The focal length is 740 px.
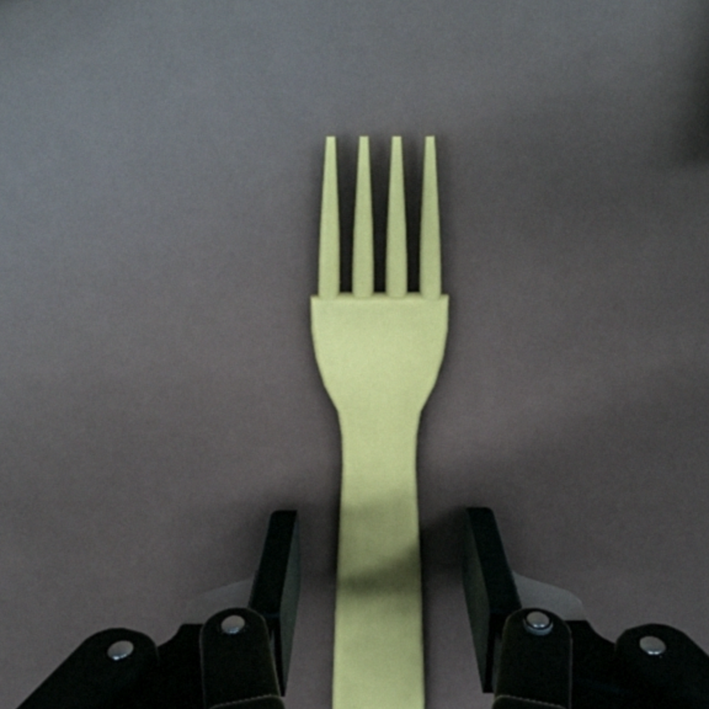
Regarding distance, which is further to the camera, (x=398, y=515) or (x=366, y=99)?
(x=398, y=515)

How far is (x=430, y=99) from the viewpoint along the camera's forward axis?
142 mm

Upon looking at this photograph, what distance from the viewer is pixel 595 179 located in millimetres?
147

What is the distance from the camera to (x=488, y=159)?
146 millimetres

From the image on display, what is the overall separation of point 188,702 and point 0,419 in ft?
0.263

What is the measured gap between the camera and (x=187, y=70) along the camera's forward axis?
5.56 inches

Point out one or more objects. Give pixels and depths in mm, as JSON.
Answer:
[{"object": "yellow fork", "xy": [377, 586], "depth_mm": 175}]

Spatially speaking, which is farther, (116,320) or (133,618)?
(133,618)

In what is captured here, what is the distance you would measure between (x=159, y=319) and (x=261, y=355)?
0.023 meters

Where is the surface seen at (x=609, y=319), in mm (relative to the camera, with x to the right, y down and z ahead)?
(55, -7, 157)

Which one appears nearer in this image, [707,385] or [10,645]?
[707,385]

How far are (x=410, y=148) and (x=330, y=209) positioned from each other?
0.020 metres

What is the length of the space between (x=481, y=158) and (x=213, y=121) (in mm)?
53

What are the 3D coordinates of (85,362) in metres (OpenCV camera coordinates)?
(-0.059, 0.002, 0.162)

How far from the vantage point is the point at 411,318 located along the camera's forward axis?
0.152 metres

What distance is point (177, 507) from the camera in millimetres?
175

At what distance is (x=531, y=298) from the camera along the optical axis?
155 millimetres

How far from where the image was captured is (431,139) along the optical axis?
13.9cm
